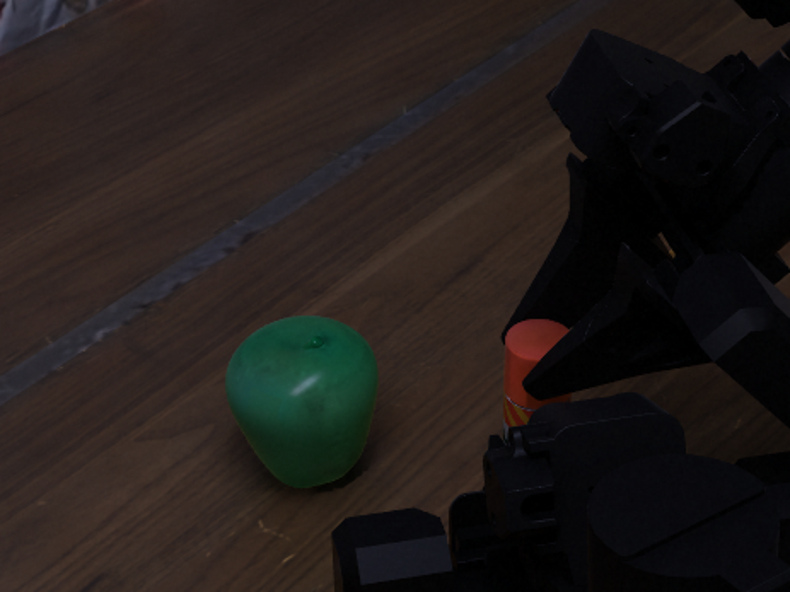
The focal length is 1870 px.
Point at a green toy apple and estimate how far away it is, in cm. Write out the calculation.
Position in the image: (316, 422)
Edge pixels: (272, 322), (347, 472)
Size in pixels = sqrt((347 - 272)^2 + (472 - 322)^2) = 168 px
True size ≈ 7.7 cm
Depth = focal length * true size / size in pixels = 1870 * 7.7 / 168 = 85.7 cm
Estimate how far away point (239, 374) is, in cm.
83.8
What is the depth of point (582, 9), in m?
1.265
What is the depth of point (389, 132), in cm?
113.5
